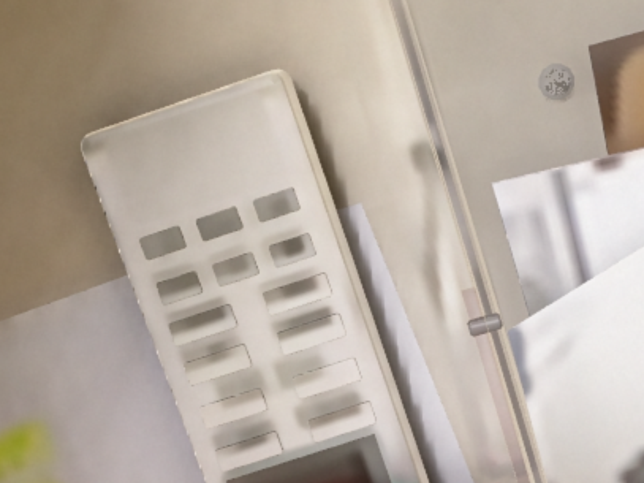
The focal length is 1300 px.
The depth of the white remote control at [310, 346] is 272 millimeters.
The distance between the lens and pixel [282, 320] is 272 millimeters.
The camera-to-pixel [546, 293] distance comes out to 249 millimeters.
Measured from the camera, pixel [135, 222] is 271 millimeters away.
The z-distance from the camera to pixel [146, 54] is 289 millimeters.
